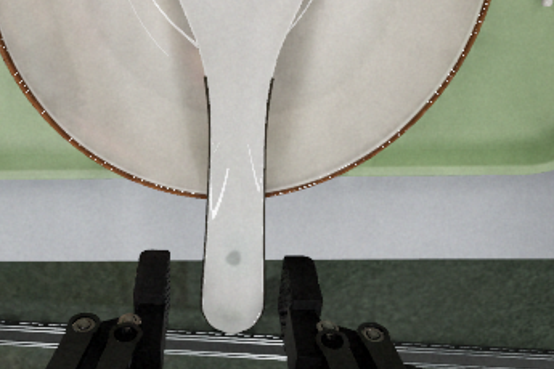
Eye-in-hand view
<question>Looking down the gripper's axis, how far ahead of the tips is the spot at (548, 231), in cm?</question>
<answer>8.1 cm</answer>
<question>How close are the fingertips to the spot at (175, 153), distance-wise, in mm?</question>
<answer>41 mm</answer>
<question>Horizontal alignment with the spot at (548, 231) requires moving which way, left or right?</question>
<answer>right</answer>
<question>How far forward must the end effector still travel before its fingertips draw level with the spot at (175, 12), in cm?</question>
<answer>6.9 cm</answer>
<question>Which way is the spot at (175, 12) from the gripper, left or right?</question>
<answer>left</answer>
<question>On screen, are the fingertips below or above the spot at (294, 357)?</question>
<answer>above</answer>
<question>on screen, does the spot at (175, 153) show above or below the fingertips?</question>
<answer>above</answer>
